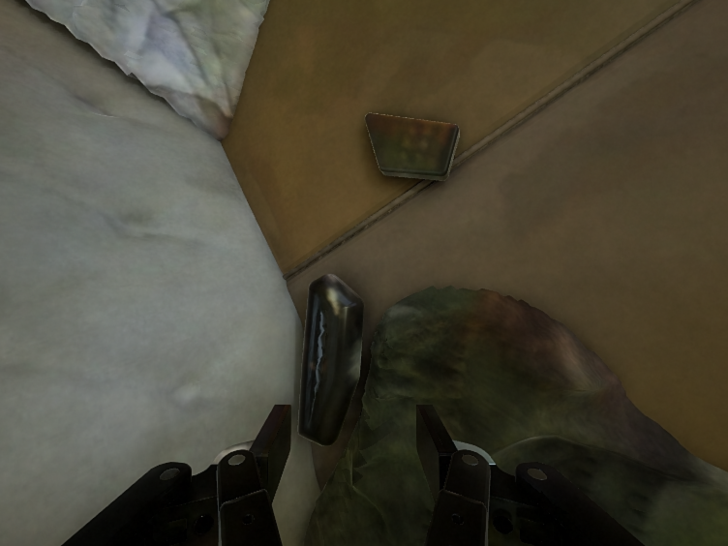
1. Which way should the end effector shift to line up with the dark elongated block near column 325, row 318, left or right?
(A) left
(B) right
(A) left
2. If we only count the gripper's forward direction, how far is the dark elongated block near column 325, row 318 from the fingertips?
(A) 0.099 m
(B) 0.143 m
(A) 0.099 m
3. How much more must the gripper move forward for its fingers to be level with the small dark flat block near column 410, row 138?
(A) 0.051 m
(B) 0.481 m
(C) 0.227 m
(D) 0.107 m
(D) 0.107 m
